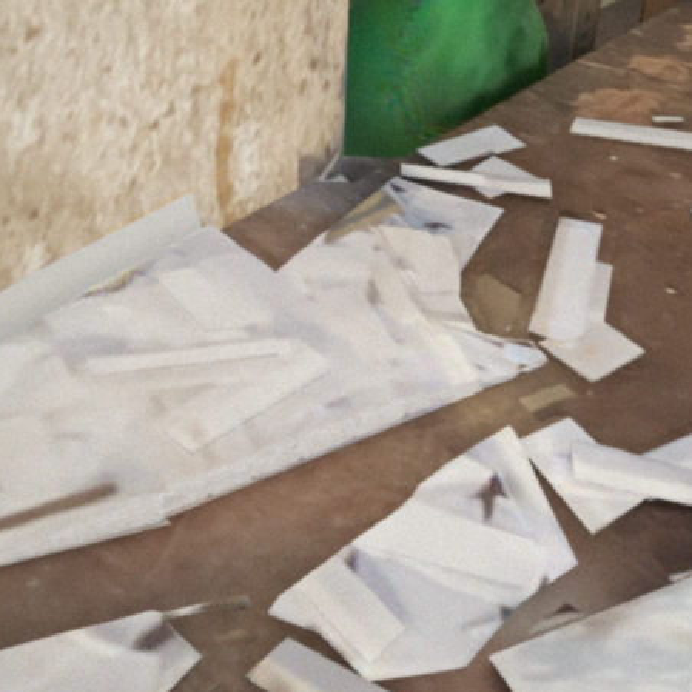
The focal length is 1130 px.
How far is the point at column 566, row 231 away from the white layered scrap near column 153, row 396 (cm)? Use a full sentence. A straight line from the point at column 566, row 231 to the white layered scrap near column 153, row 396 would be 16.7 cm long.
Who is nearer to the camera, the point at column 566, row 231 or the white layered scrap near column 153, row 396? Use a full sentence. When the point at column 566, row 231 and the white layered scrap near column 153, row 396 are compared by distance to the camera, the closer is the white layered scrap near column 153, row 396.
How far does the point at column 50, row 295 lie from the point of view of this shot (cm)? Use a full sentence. The depth at the point at column 50, row 295 is 33.3 cm.
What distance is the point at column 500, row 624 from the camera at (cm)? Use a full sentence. The estimated depth of the point at column 500, row 624 from the camera is 26.1 cm.
